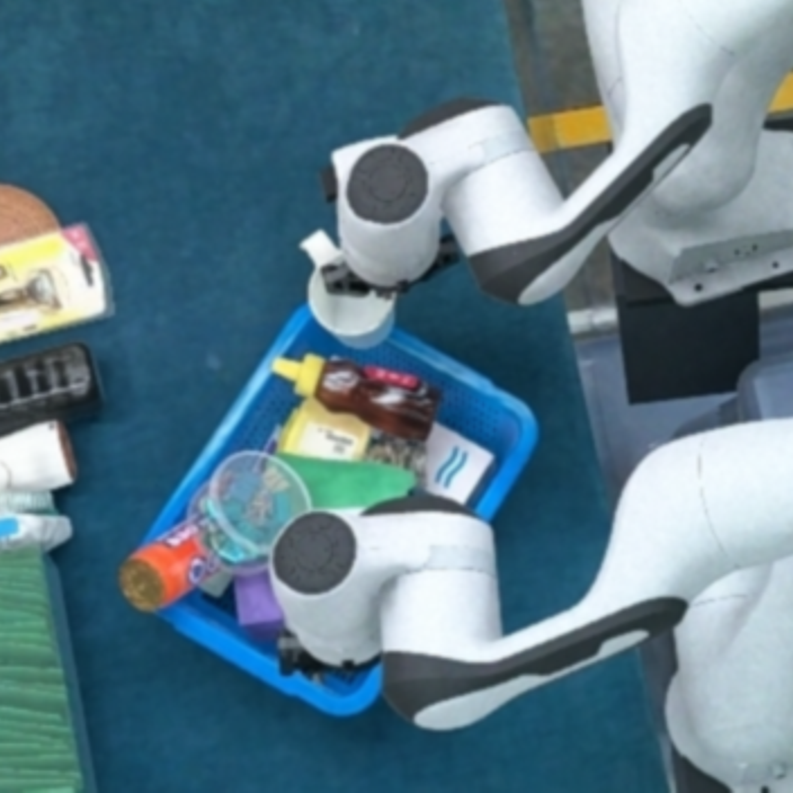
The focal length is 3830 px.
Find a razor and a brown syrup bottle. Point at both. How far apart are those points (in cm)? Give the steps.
Razor: pixel (79, 275), depth ≈ 381.2 cm
Brown syrup bottle: pixel (352, 395), depth ≈ 361.4 cm
Gap across the image ≈ 29.3 cm
Depth gap = 381.2 - 361.4 = 19.8 cm
Straight-line distance = √(gap across the image² + depth gap²) = √(29.3² + 19.8²) = 35.4 cm
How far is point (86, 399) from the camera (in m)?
3.711
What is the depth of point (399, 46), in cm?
386.6
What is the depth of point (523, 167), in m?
3.250
